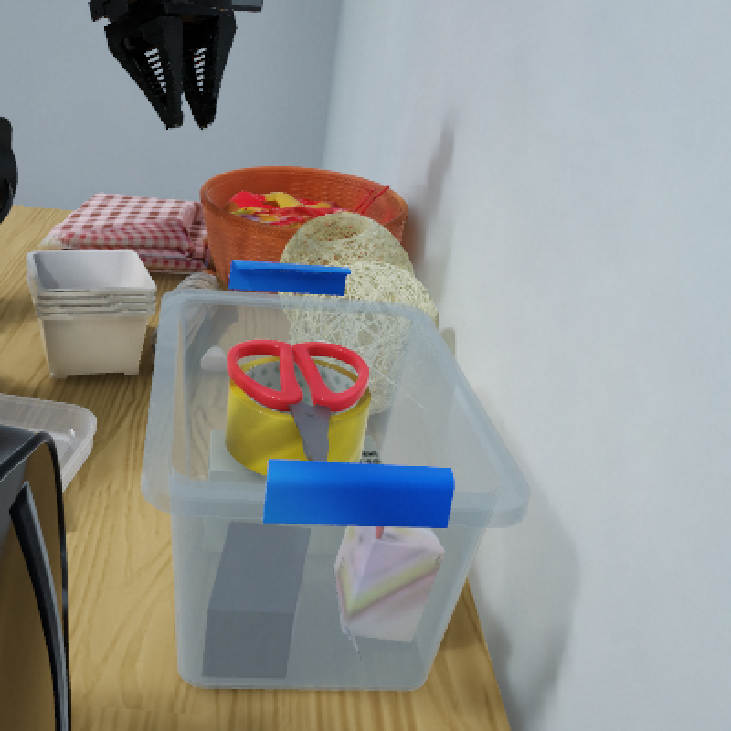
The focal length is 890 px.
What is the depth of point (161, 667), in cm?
48.1
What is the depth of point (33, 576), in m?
0.296
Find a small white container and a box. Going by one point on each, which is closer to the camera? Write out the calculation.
Small white container: pixel (110, 311), depth ≈ 74.3 cm
Box: pixel (295, 572), depth ≈ 42.8 cm
Depths: 42.8 < 74.3
Answer: box
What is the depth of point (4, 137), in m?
0.640
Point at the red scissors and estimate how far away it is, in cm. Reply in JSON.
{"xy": [311, 443], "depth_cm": 48.4}
